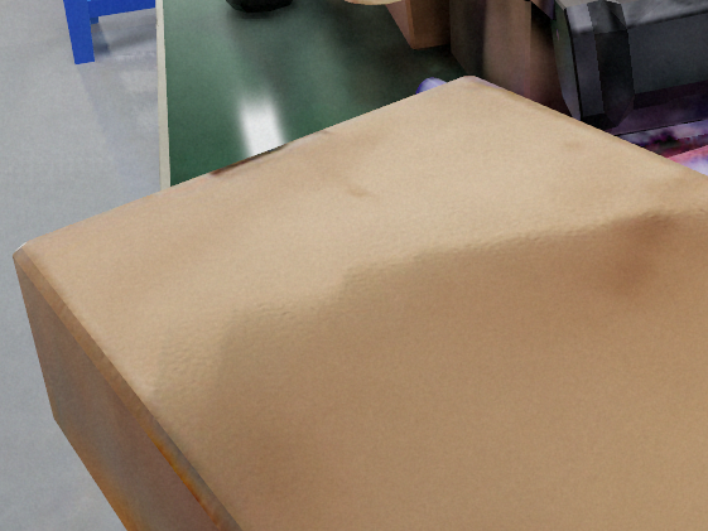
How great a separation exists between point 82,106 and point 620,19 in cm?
213.4

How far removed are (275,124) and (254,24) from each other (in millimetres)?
127

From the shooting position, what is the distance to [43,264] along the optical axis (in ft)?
0.638

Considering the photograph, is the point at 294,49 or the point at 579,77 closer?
the point at 579,77

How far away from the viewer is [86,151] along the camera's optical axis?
199.6cm

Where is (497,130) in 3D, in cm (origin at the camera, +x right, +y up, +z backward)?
(3.6, 3.4, -22.5)

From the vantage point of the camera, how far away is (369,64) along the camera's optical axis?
1.340 feet

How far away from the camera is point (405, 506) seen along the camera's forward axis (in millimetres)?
128

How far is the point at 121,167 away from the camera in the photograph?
191.7cm

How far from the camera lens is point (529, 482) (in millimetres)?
130

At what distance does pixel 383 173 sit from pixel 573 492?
10.4cm

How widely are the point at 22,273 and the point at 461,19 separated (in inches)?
9.40

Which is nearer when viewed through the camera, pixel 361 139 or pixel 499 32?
pixel 361 139

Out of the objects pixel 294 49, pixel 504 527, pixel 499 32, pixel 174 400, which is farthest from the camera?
pixel 294 49

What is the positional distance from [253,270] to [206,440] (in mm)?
49

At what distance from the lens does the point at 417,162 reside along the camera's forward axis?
0.216 m

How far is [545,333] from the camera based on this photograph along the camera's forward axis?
0.158 m

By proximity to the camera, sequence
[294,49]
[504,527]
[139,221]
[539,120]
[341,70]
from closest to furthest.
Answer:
[504,527], [139,221], [539,120], [341,70], [294,49]

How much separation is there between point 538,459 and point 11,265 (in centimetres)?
163.3

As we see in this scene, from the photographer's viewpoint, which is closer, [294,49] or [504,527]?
[504,527]

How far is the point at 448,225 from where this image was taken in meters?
0.191

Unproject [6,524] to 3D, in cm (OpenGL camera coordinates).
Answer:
(-43.5, -32.4, -112.4)

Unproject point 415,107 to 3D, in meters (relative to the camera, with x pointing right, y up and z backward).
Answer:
(0.017, 0.043, -0.241)
